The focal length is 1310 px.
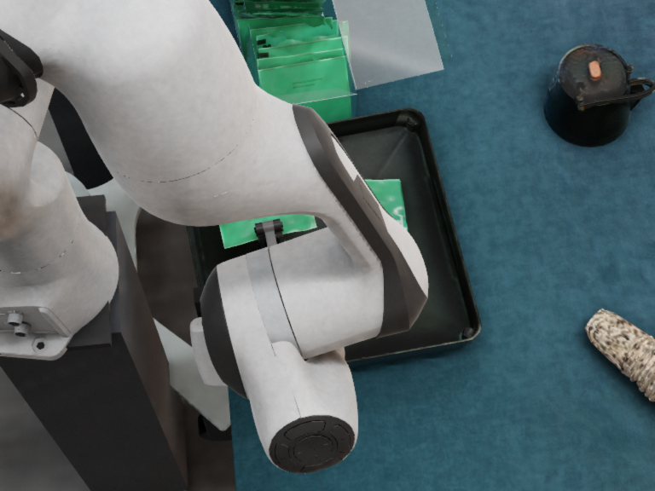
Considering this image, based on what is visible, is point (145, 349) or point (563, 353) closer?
point (563, 353)

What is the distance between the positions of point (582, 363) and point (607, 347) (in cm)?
3.4

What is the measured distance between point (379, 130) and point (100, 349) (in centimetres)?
38.5

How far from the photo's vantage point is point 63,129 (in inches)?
77.51

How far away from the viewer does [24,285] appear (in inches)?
49.57

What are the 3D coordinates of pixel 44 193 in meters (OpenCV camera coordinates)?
(-0.245, -0.046, 1.140)

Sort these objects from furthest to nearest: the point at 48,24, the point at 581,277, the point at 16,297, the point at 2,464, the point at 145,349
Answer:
the point at 2,464
the point at 145,349
the point at 581,277
the point at 16,297
the point at 48,24

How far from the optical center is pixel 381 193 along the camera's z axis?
4.616ft

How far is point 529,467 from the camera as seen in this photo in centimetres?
130.4

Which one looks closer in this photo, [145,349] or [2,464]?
[145,349]

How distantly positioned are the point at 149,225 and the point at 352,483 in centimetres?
99.7

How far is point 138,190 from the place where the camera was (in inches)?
32.80

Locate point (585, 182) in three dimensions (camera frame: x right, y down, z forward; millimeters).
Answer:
(281, -68, 1430)

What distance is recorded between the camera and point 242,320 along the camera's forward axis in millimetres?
1011

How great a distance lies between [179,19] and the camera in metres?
0.750

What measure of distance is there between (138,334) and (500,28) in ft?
1.800

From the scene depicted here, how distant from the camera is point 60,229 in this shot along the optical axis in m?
1.204

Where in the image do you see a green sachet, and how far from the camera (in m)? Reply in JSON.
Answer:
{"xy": [297, 47], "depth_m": 1.418}
